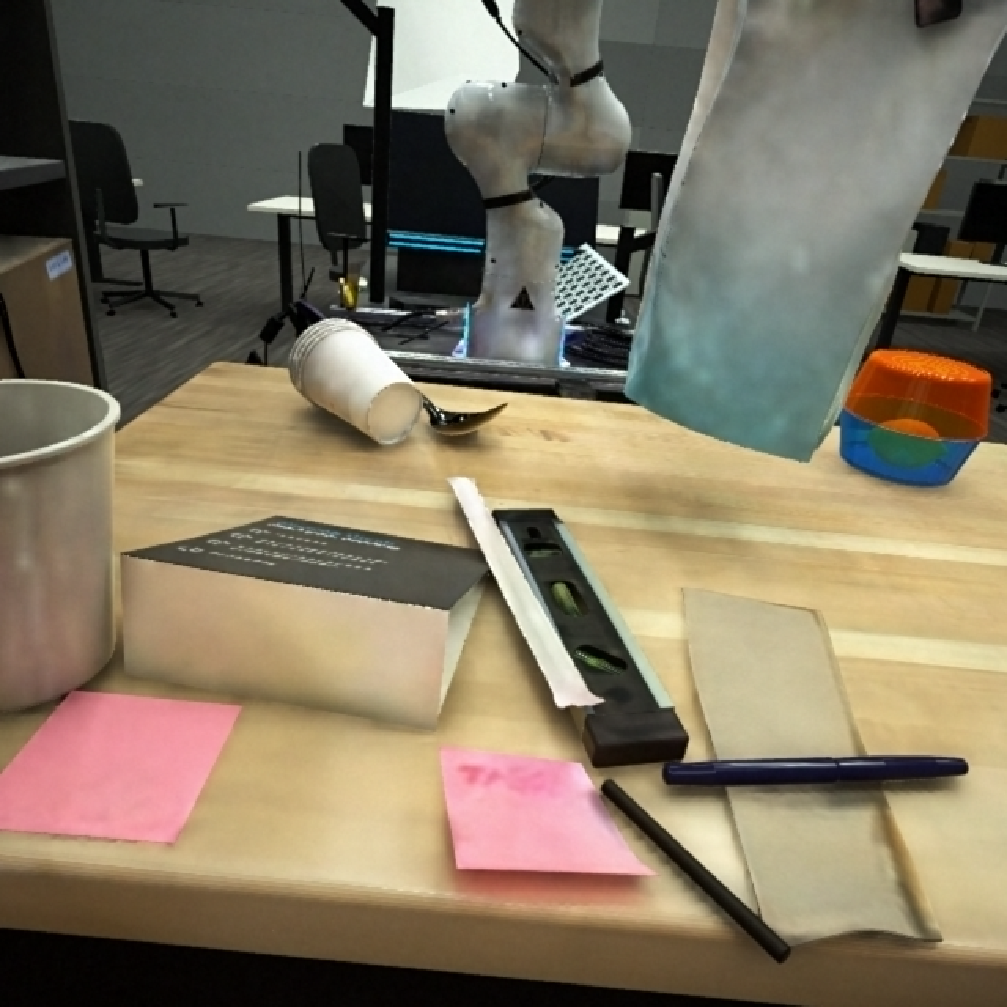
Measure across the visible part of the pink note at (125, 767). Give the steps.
Actual size ≈ 7.7 cm
Opposite edges: (14, 758), (209, 774)
Apparent size = √((209 − 14)² + (774 − 758)²) = 196 px
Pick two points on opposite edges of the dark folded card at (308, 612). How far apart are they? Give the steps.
Actual size ≈ 16.7 cm
Opposite edges: (121, 578), (465, 641)
Apparent size = √((465 − 121)² + (641 − 578)²) = 350 px
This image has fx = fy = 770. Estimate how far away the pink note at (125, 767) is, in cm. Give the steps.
Depth = focal length × actual size ÷ apparent size = 770 × 7.7 ÷ 196 = 30.2 cm
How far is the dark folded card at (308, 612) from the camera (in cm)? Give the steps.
Depth = focal length × actual size ÷ apparent size = 770 × 16.7 ÷ 350 = 36.7 cm
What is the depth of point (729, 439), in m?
0.52
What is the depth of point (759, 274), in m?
0.48
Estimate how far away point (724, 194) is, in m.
0.48
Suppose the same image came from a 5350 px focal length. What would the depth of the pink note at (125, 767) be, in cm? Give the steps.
Depth = focal length × actual size ÷ apparent size = 5350 × 7.7 ÷ 196 = 210.2 cm
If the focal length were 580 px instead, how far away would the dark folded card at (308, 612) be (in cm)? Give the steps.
Depth = focal length × actual size ÷ apparent size = 580 × 16.7 ÷ 350 = 27.7 cm
